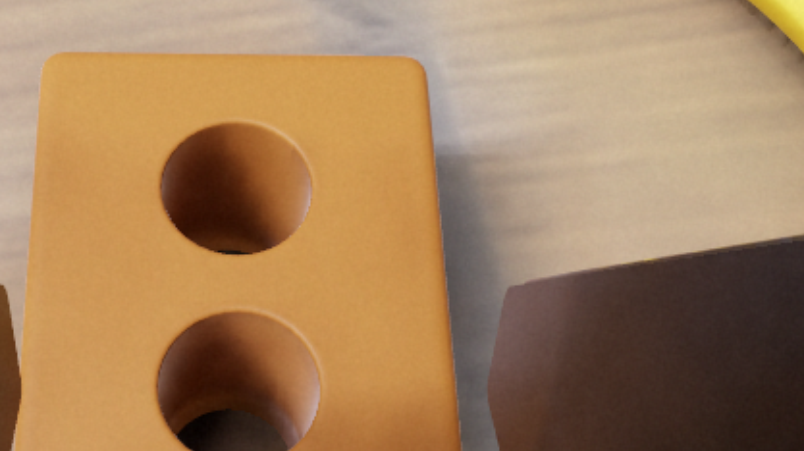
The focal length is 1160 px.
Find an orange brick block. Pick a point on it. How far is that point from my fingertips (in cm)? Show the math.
Where the fingertips would meet: pixel (254, 334), depth ~ 9.3 cm
Orange brick block: pixel (278, 141), depth ~ 15.9 cm
Forward = object depth - fingertip depth = 15.9 - 9.3 = 6.6 cm
Right of the fingertips ~ 0.5 cm
Down from the fingertips ~ -2.3 cm
Distance = sqrt(forward**2 + right**2 + down**2) = sqrt(6.6**2 + 0.5**2 + (-2.3)**2) = 7.0 cm
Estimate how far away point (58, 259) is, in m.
0.149
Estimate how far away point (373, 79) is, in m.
0.162
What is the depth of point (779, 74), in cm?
21.4
